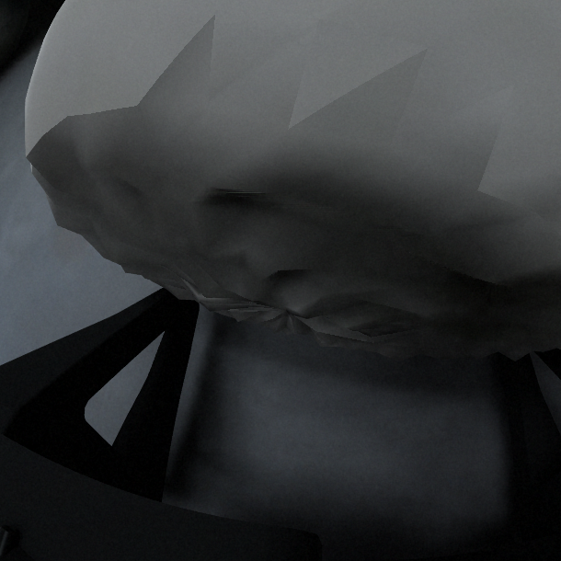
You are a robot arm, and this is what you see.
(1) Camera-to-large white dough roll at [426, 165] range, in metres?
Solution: ~0.024 meters.
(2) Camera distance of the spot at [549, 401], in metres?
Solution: ~0.102 meters.
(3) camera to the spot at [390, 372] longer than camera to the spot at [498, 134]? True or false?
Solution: True.
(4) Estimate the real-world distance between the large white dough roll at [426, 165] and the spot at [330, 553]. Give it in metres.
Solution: ~0.127 meters.
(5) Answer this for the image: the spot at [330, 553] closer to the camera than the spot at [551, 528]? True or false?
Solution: False.
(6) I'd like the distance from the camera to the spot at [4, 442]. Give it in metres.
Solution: ~0.046 meters.
